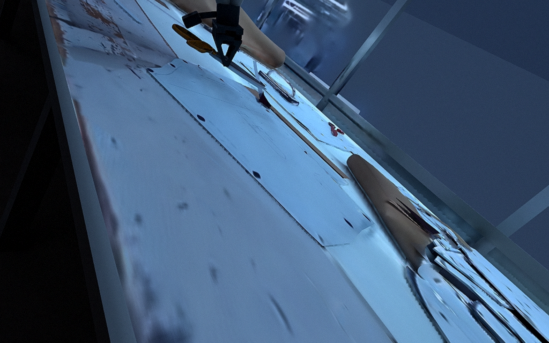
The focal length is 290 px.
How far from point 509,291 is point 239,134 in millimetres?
878

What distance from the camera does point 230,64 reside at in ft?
2.594

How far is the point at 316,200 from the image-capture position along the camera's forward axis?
0.578 meters

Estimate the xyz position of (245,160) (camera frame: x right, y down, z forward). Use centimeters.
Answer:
(-5.1, -2.0, 51.9)

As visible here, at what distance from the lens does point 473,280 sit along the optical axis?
28.73 inches

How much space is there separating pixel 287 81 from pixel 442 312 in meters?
1.145

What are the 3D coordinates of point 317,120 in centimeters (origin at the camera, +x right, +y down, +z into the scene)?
(21.9, -26.0, 147.7)

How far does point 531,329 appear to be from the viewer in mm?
726

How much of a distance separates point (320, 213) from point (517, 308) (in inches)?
24.18

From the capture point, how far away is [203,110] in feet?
1.916

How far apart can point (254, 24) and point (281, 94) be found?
32.63 inches

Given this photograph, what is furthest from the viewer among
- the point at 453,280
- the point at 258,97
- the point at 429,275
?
the point at 258,97

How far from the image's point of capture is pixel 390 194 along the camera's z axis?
2.780 feet

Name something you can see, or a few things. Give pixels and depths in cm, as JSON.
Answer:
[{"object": "orange handled scissors", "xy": [187, 36], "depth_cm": 71.5}, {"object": "pale blue pattern sheet", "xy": [339, 220], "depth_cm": 57.3}]

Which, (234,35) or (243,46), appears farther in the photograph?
(243,46)

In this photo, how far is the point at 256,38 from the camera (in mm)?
1905

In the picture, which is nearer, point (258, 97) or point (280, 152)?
point (280, 152)

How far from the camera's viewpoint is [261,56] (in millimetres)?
2043
